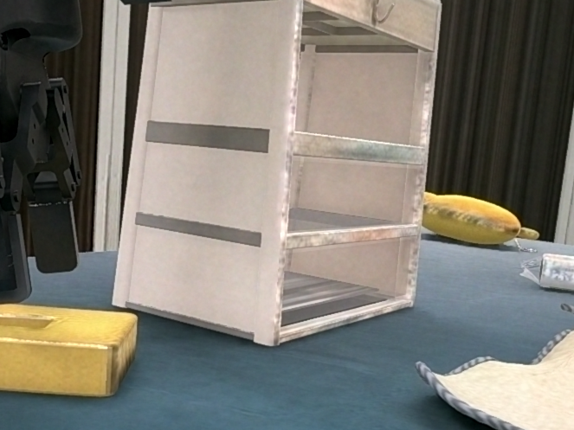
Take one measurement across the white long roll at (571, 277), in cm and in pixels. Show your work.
True size ≈ 3.5 cm
Opposite edges: (570, 290), (573, 256)
Size in the image = √((573 - 570)² + (290 - 256)²) = 34 px
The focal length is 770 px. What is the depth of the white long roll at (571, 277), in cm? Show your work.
Depth = focal length × true size / size in the image = 770 × 3.5 / 34 = 79.3 cm
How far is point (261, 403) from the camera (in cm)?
36.5
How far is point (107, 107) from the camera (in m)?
1.410
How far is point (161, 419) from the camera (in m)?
0.334
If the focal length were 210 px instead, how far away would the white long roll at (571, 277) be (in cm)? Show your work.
Depth = focal length × true size / size in the image = 210 × 3.5 / 34 = 21.6 cm
